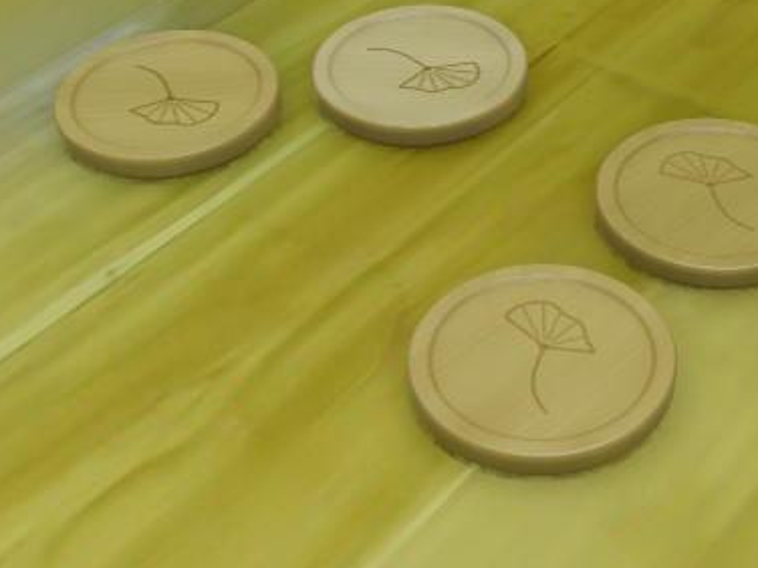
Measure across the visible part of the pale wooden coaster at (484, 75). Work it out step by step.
Physical size ≈ 7.6 cm
Edge pixels: (310, 76), (527, 76)
Size in the image = 527 − 310 = 217 px
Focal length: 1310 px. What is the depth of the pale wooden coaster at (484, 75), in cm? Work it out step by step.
Depth = focal length × physical size ÷ size in the image = 1310 × 7.6 ÷ 217 = 45.9 cm
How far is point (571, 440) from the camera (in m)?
0.35
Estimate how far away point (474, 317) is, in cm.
38.3
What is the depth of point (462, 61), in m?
0.47
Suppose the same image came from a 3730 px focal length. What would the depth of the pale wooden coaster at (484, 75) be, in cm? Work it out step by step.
Depth = focal length × physical size ÷ size in the image = 3730 × 7.6 ÷ 217 = 130.6 cm
